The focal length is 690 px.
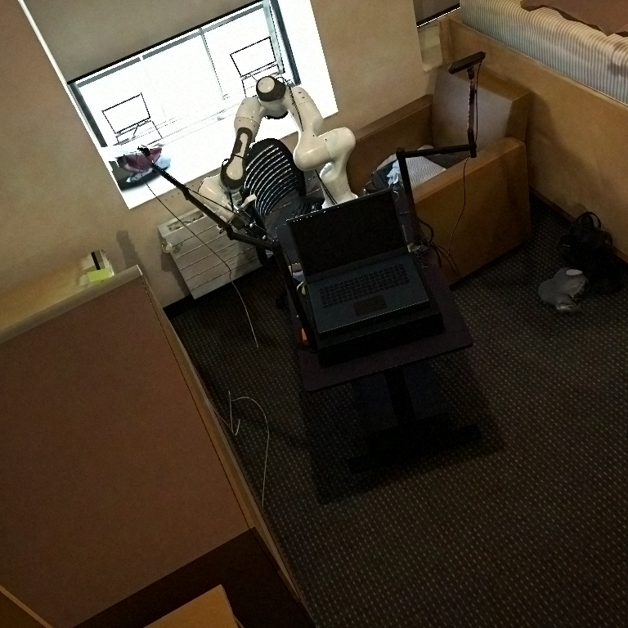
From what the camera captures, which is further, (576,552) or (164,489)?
(576,552)

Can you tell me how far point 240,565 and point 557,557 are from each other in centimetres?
115.6

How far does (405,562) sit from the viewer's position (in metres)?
2.610

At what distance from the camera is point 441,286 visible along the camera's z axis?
2.593 meters

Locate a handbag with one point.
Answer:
(579, 244)

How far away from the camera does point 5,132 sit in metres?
3.088

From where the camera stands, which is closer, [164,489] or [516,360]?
[164,489]

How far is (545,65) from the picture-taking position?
3012mm

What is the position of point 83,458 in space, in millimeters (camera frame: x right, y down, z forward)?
(-769, 482, 2322)

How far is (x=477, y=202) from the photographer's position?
326.0cm

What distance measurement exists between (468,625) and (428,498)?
505 millimetres

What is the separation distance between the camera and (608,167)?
9.554 feet

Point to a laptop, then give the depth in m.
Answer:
(364, 262), 2.568 m

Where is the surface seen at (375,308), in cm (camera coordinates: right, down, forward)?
(21.4, -1.8, 240.4)

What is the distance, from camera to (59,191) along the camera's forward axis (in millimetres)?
3335

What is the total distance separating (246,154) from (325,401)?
1.216m

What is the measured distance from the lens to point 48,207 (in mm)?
3356

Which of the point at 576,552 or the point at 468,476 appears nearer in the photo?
the point at 576,552

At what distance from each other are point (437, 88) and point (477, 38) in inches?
12.35
